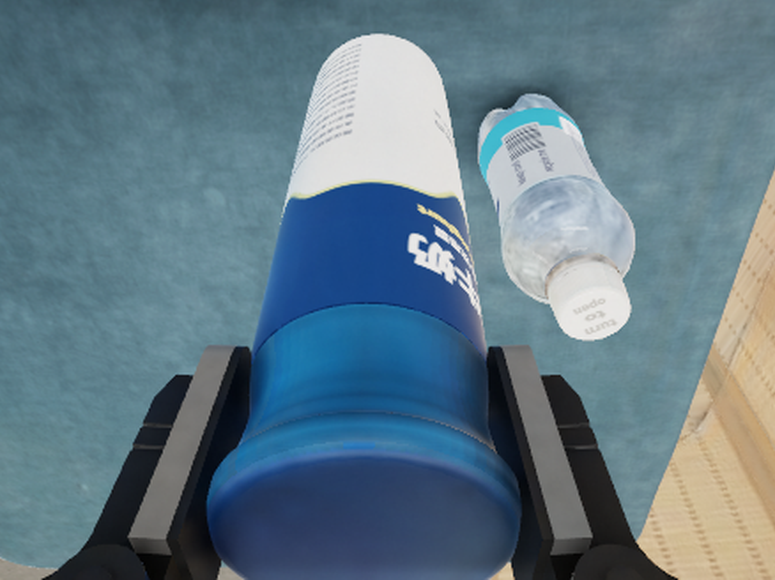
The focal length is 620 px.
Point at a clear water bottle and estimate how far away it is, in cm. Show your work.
Location: (544, 184)
Opposite edges: (497, 212), (599, 177)
Span in the image = √((599 − 497)² + (212 − 177)²) = 108 px
Physical span ≈ 5.1 cm
Distance = focal length × physical span ÷ span in the image = 620 × 5.1 ÷ 108 = 29.3 cm
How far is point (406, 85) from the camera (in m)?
0.182
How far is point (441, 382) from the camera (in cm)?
9.7
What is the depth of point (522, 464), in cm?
9.0
